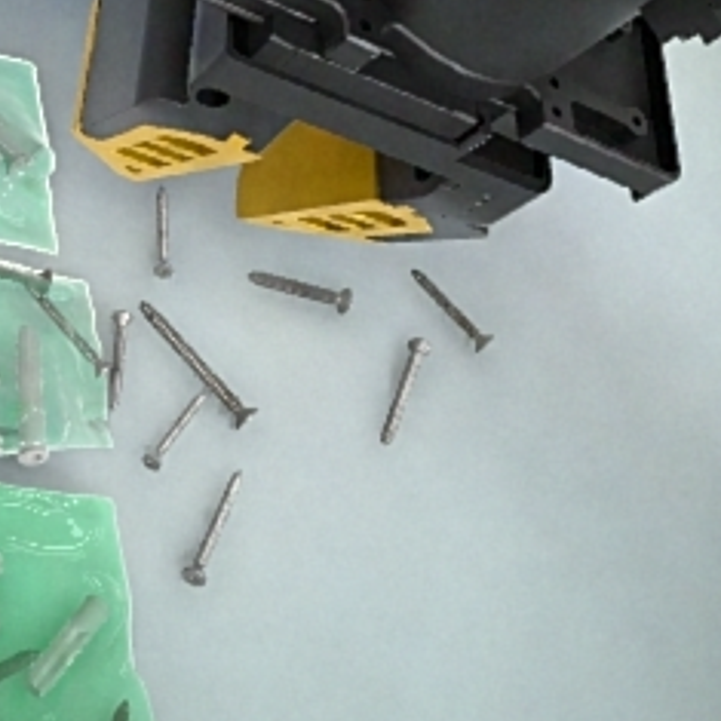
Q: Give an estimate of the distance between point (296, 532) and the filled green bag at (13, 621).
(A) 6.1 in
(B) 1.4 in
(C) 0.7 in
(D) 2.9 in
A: D
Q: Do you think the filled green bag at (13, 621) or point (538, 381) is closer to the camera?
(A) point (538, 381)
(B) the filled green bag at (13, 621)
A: B
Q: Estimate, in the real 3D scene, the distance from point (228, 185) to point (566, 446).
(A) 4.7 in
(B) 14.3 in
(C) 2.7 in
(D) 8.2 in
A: A
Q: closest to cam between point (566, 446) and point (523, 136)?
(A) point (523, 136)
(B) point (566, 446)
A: A
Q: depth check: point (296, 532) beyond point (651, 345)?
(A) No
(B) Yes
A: A
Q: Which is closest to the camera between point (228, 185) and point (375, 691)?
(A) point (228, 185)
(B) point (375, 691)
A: B
